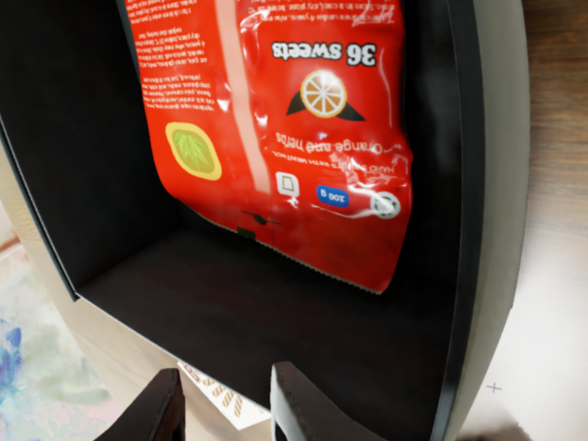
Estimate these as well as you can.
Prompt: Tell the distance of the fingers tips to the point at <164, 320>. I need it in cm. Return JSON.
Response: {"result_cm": 5.9}

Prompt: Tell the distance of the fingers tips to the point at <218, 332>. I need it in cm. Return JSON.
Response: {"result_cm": 3.9}

